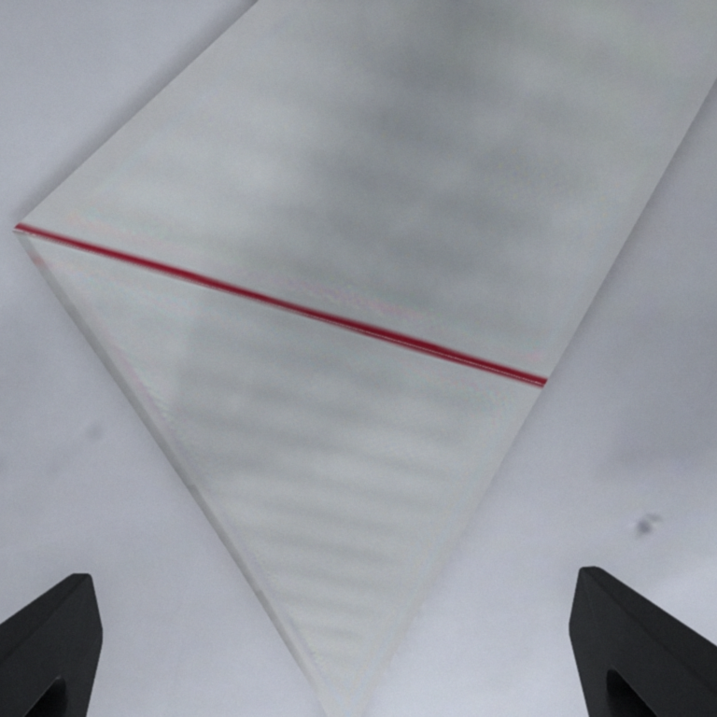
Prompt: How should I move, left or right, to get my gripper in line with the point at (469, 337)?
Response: right

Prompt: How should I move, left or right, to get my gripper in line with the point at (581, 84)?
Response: right

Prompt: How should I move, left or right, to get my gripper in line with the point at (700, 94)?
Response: right

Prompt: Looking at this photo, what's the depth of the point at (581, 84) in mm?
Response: 93

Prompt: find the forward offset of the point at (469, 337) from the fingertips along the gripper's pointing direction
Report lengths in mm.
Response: 21

